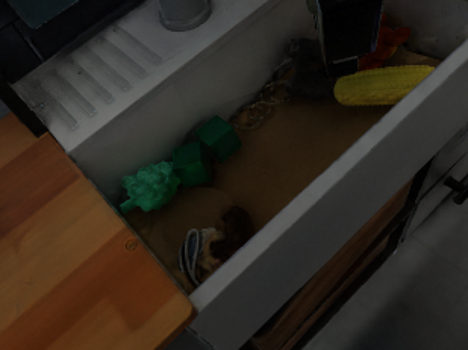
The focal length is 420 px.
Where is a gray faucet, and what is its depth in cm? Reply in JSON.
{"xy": [190, 6], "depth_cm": 36.6}
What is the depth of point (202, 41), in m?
0.369
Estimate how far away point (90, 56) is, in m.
0.394
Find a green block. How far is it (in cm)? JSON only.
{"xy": [190, 168], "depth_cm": 39.2}
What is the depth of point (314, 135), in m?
0.398
